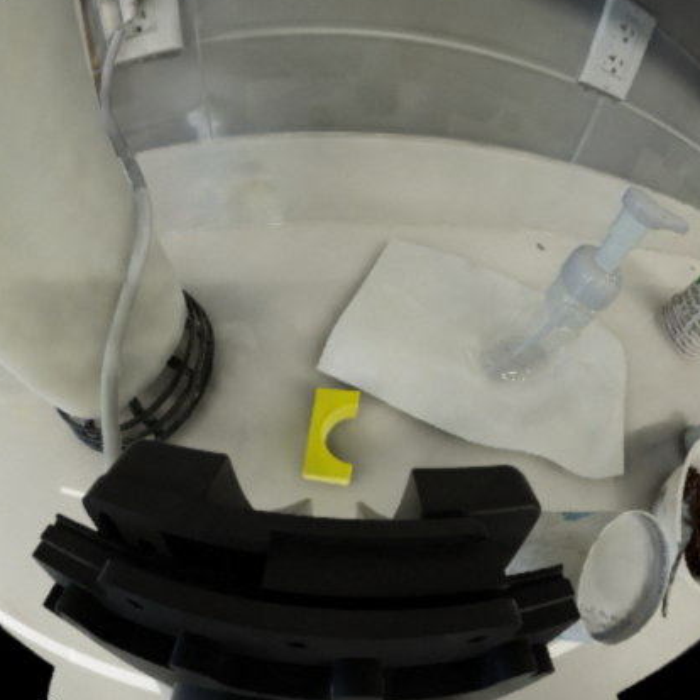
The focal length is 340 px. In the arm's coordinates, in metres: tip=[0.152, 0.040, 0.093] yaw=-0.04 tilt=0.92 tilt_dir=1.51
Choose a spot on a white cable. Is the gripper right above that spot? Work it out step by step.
White cable: pixel (125, 310)
Spot straight below the gripper: (333, 510)
Gap right in the image ≈ -0.107 m
Gap up in the image ≈ 0.070 m
Image right, in the arm's axes = (cos(yaw), sin(yaw)) = (cos(-0.04), sin(-0.04)) = (0.999, -0.040)
Image up, in the arm's axes = (-sin(yaw), cos(yaw)) = (0.040, 0.999)
Move = gap right × image right + gap up × image up = -0.107 × (0.999, -0.040) + 0.070 × (0.040, 0.999) = (-0.104, 0.074) m
Goal = tip + move = (0.152, 0.040) + (-0.104, 0.074) = (0.048, 0.114) m
Length of the move = √((-0.104)² + 0.074²) = 0.128 m
Lined up (within 0.02 m)? 0.128 ≥ 0.02, so no
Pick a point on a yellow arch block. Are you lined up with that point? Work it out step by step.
Yellow arch block: pixel (315, 460)
Spot straight below the gripper: (333, 510)
Gap right in the image ≈ -0.014 m
Gap up in the image ≈ 0.030 m
Image right, in the arm's axes = (cos(yaw), sin(yaw)) = (cos(-0.04), sin(-0.04)) = (0.999, -0.040)
Image up, in the arm's axes = (-sin(yaw), cos(yaw)) = (0.040, 0.999)
Move = gap right × image right + gap up × image up = -0.014 × (0.999, -0.040) + 0.030 × (0.040, 0.999) = (-0.013, 0.031) m
Goal = tip + move = (0.152, 0.040) + (-0.013, 0.031) = (0.139, 0.071) m
Length of the move = √((-0.013)² + 0.031²) = 0.034 m
Lined up (within 0.02 m)? 0.034 ≥ 0.02, so no
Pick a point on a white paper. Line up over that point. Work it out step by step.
White paper: pixel (418, 355)
Spot straight below the gripper: (333, 510)
Gap right in the image ≈ 0.059 m
Gap up in the image ≈ 0.120 m
Image right, in the arm's axes = (cos(yaw), sin(yaw)) = (cos(-0.04), sin(-0.04)) = (0.999, -0.040)
Image up, in the arm's axes = (-sin(yaw), cos(yaw)) = (0.040, 0.999)
Move = gap right × image right + gap up × image up = 0.059 × (0.999, -0.040) + 0.120 × (0.040, 0.999) = (0.064, 0.118) m
Goal = tip + move = (0.152, 0.040) + (0.064, 0.118) = (0.216, 0.158) m
Length of the move = √(0.064² + 0.118²) = 0.134 m
Already lined up (within 0.02 m)? 0.134 ≥ 0.02, so no
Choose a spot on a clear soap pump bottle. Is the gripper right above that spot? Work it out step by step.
Clear soap pump bottle: pixel (525, 350)
Spot straight below the gripper: (333, 510)
Gap right in the image ≈ 0.134 m
Gap up in the image ≈ 0.108 m
Image right, in the arm's axes = (cos(yaw), sin(yaw)) = (cos(-0.04), sin(-0.04)) = (0.999, -0.040)
Image up, in the arm's axes = (-sin(yaw), cos(yaw)) = (0.040, 0.999)
Move = gap right × image right + gap up × image up = 0.134 × (0.999, -0.040) + 0.108 × (0.040, 0.999) = (0.138, 0.103) m
Goal = tip + move = (0.152, 0.040) + (0.138, 0.103) = (0.290, 0.143) m
Length of the move = √(0.138² + 0.103²) = 0.172 m
Lined up (within 0.02 m)? 0.172 ≥ 0.02, so no
